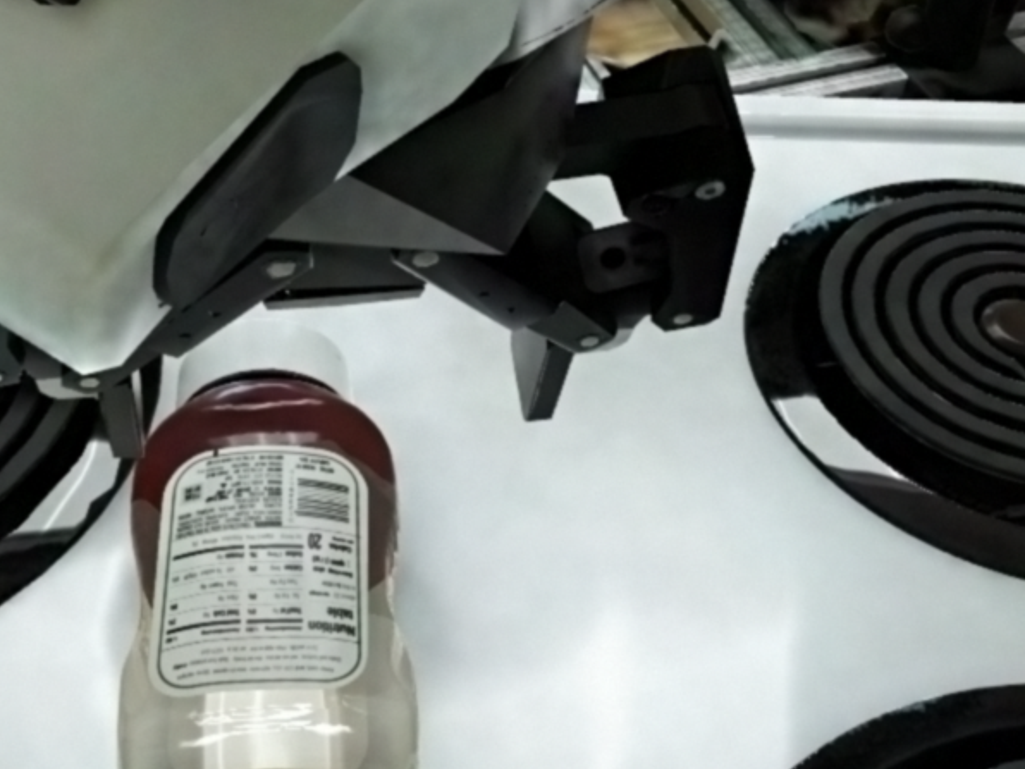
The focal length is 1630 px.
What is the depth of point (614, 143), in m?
0.283
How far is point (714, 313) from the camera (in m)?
0.323
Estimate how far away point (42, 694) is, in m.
0.440
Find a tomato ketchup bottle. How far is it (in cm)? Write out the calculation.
Location: (250, 730)
Endpoints: (139, 621), (395, 621)
Apparent span = 395 - 139 = 256 px
Physical span ≈ 6.4 cm
Depth = focal length × physical span / apparent span = 1630 × 6.4 / 256 = 40.8 cm
